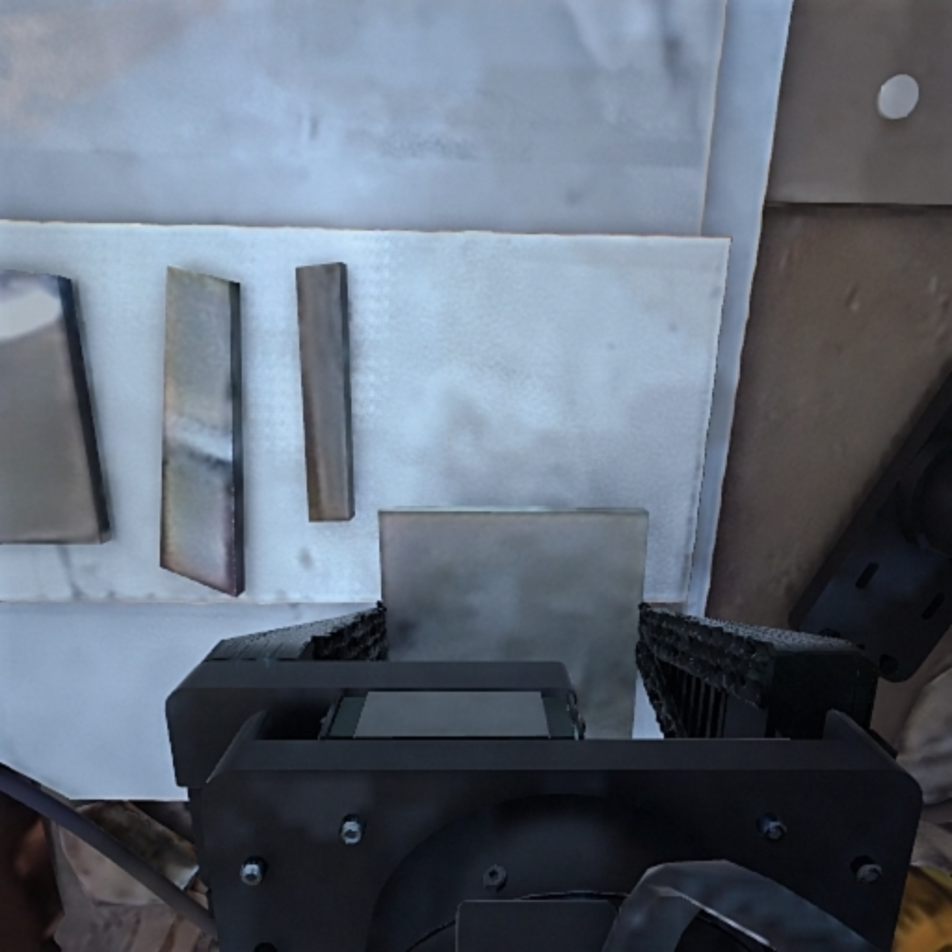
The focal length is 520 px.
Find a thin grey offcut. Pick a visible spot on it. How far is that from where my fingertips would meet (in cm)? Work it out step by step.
Where the fingertips would meet: at (510, 624), depth ~ 17.6 cm
Thin grey offcut: at (330, 480), depth ~ 22.0 cm
Ahead = object depth - fingertip depth = 22.0 - 17.6 = 4.4 cm
Right of the fingertips ~ -7.4 cm
Down from the fingertips ~ -4.9 cm
Straight-line distance = sqrt(ahead**2 + right**2 + down**2) = sqrt(4.4**2 + (-7.4)**2 + (-4.9)**2) = 9.9 cm
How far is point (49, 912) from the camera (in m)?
0.311
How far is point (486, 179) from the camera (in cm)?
20.8
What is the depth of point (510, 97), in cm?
20.2
